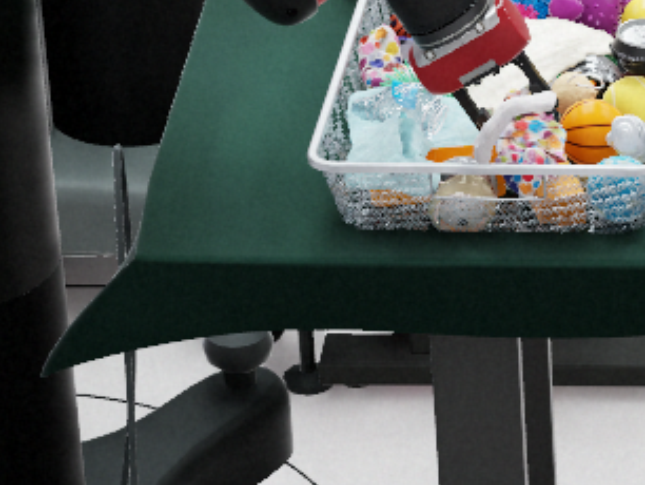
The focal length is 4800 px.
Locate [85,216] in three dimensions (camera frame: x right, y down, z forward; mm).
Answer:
(-278, -31, 5615)

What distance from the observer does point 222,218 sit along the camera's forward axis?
14.220ft

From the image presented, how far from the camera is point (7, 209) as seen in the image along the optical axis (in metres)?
4.613

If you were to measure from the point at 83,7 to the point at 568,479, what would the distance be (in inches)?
32.38

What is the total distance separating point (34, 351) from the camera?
184.93 inches

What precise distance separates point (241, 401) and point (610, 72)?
85.6 cm

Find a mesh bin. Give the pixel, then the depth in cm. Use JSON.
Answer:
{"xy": [325, 138], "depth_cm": 430.8}

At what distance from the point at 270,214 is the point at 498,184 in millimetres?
207

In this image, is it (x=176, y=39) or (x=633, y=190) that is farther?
(x=176, y=39)

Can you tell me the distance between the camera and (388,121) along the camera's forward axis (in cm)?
429.8

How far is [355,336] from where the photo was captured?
5546 millimetres

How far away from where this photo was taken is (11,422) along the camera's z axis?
4.711 metres

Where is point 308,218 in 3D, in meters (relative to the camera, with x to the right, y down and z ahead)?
(-0.012, -0.022, 4.324)

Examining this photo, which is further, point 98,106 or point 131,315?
point 98,106

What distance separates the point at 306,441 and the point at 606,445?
0.338 m

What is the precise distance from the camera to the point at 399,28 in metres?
4.470

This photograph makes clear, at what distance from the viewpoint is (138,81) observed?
18.505 feet
